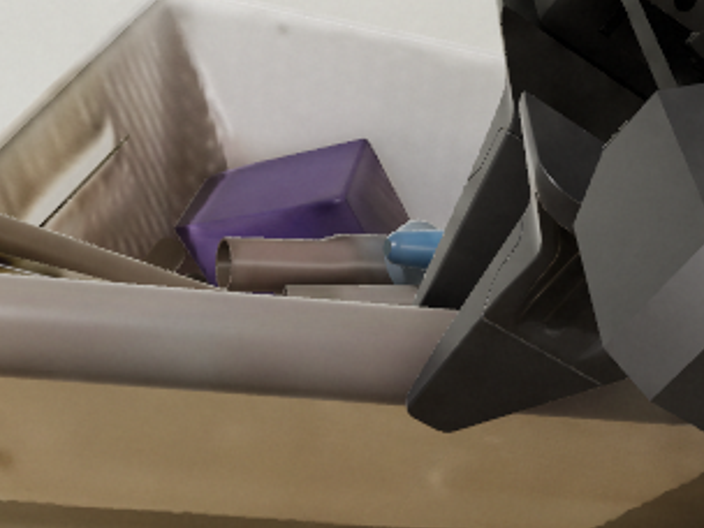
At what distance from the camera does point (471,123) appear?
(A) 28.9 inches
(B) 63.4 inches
A
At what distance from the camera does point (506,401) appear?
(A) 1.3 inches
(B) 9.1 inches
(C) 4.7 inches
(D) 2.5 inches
B
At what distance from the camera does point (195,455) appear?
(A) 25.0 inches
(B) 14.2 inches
B
